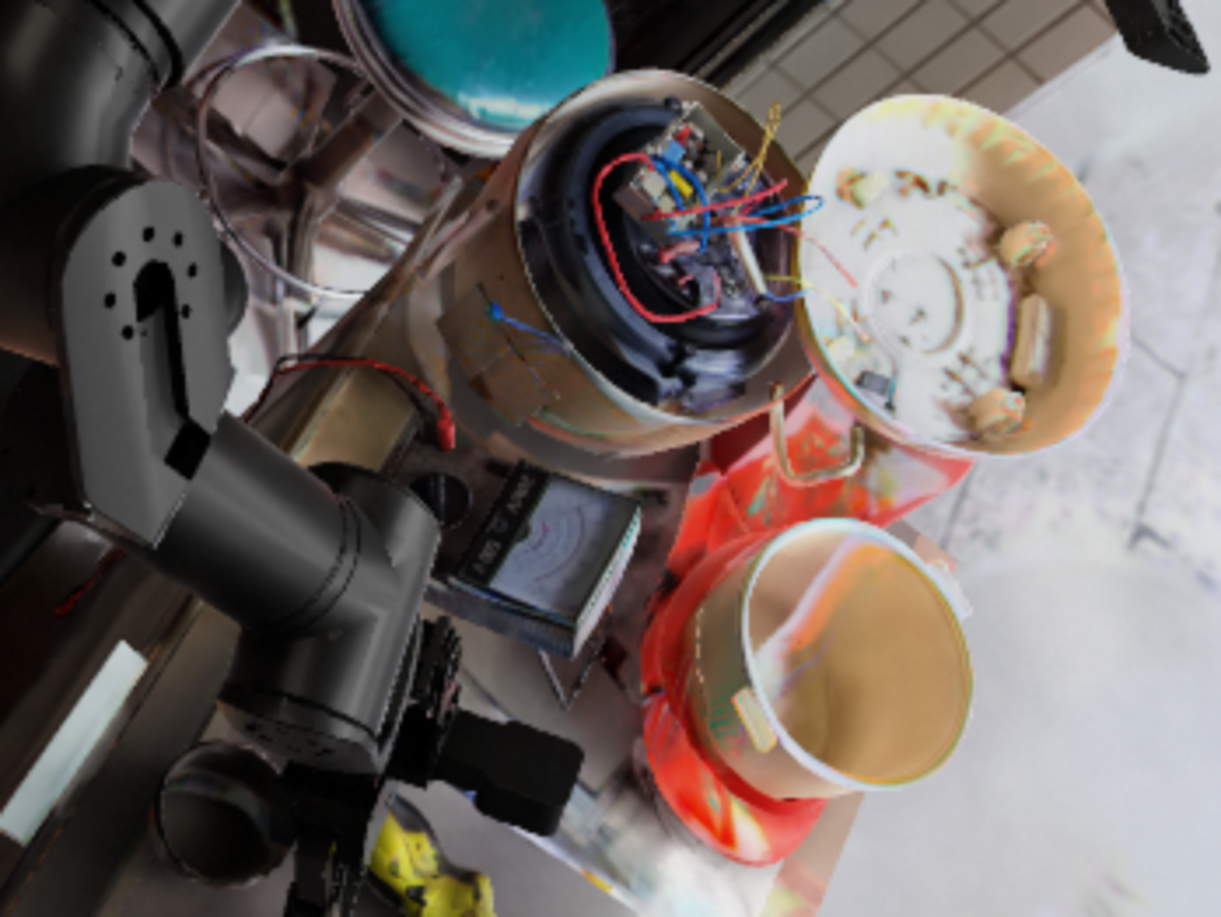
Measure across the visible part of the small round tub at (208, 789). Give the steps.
True size ≈ 9.1 cm
Edge pixels: (220, 738), (220, 889)
Size in pixels = 889 − 738 = 151 px
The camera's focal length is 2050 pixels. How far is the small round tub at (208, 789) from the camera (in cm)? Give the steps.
Depth = focal length × true size ÷ size in pixels = 2050 × 9.1 ÷ 151 = 123.5 cm
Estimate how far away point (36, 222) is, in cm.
72.7
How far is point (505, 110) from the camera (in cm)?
201.7
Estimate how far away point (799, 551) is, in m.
1.450
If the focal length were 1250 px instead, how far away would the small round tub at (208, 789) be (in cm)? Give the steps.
Depth = focal length × true size ÷ size in pixels = 1250 × 9.1 ÷ 151 = 75.3 cm
